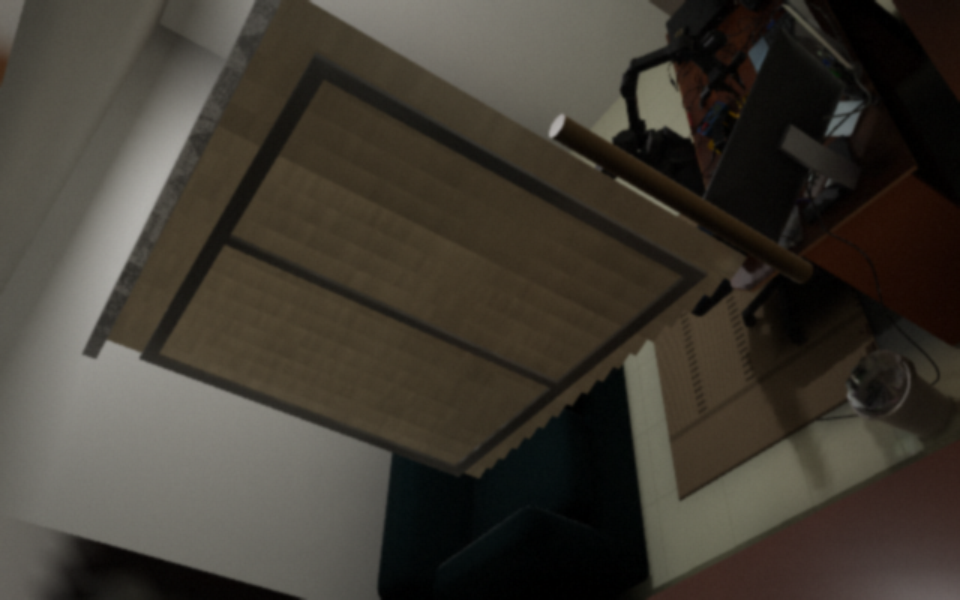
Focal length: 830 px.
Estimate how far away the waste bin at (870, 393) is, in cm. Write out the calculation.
Physical span ~ 20.1 cm
Edges: (890, 425), (911, 361)
Span in the image = sqrt((911 - 890)**2 + (425 - 361)**2) = 67 px
Distance = focal length * physical span / span in the image = 830 * 20.1 / 67 = 249.0 cm
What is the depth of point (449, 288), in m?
2.184
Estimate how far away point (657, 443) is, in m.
3.634
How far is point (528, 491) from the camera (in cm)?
353.5
